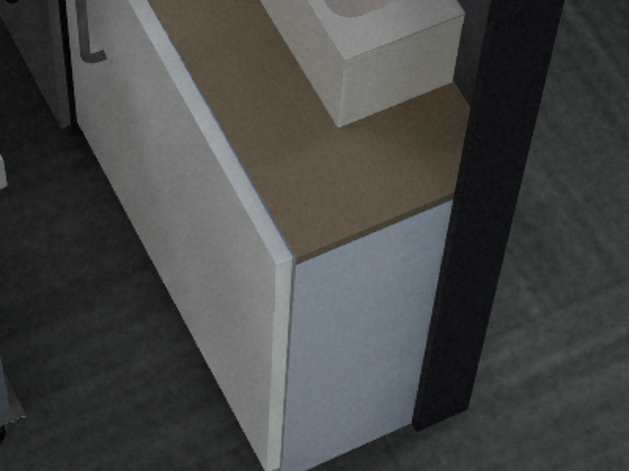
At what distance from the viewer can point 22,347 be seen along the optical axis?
85.83 inches

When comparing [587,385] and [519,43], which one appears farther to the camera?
[587,385]

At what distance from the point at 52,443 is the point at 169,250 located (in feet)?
0.745

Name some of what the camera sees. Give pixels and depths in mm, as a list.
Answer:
- white panel (145, 118): 1976 mm

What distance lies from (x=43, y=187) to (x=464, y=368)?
516 mm

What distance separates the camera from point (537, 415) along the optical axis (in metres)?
2.165

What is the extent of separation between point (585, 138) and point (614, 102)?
0.060m

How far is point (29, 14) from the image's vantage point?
7.222ft

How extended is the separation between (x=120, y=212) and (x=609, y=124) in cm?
54.8

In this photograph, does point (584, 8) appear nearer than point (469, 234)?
No

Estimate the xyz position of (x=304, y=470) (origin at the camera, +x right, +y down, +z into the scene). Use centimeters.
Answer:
(-1.0, 23.4, 212.0)

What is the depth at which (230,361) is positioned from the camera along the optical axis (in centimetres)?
204.1

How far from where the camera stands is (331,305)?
1.839 metres

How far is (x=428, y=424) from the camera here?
214.7cm

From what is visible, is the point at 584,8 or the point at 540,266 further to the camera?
the point at 584,8

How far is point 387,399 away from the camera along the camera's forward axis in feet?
6.803

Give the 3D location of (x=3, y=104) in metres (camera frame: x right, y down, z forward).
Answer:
(-0.339, -0.143, 2.332)

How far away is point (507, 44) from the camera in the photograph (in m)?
1.588
